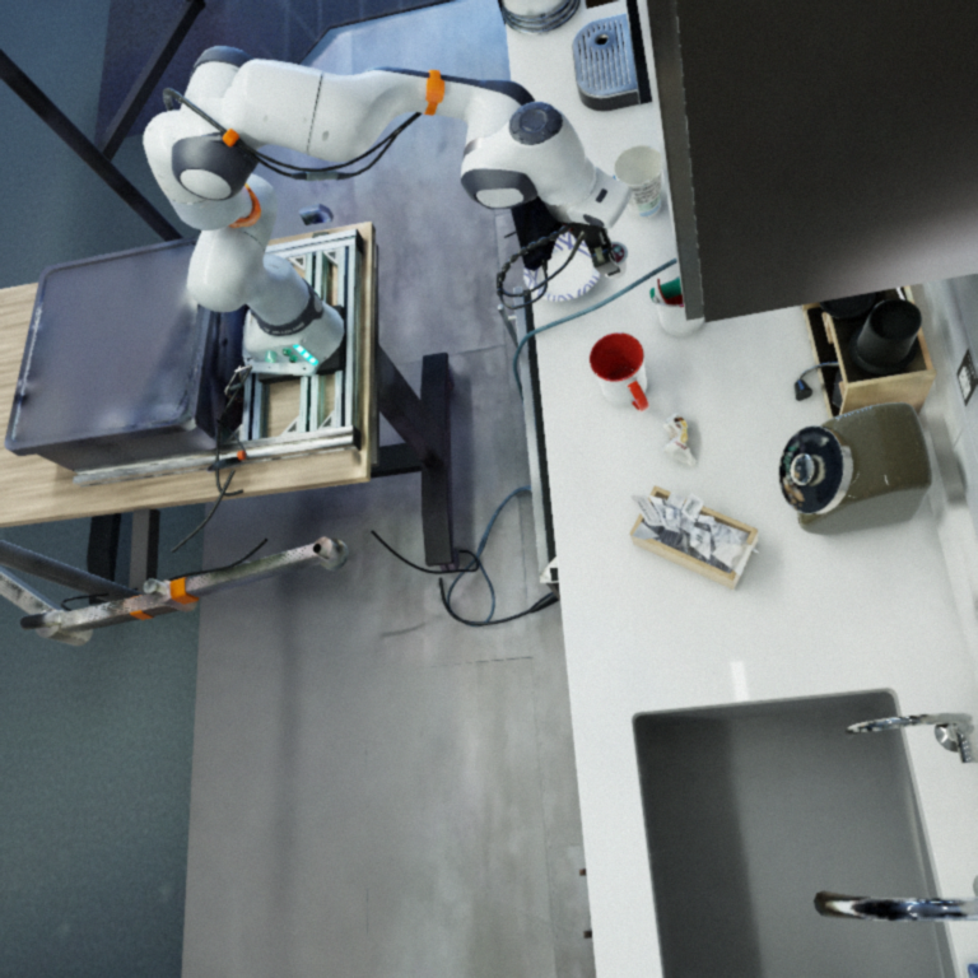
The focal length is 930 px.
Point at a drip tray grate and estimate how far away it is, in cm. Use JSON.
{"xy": [606, 74], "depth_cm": 182.0}
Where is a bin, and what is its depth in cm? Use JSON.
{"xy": [138, 366], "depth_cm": 185.3}
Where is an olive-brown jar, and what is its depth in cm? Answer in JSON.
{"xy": [889, 460], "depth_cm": 127.8}
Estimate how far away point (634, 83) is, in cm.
179.5
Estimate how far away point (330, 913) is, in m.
2.30
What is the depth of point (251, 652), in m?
2.59
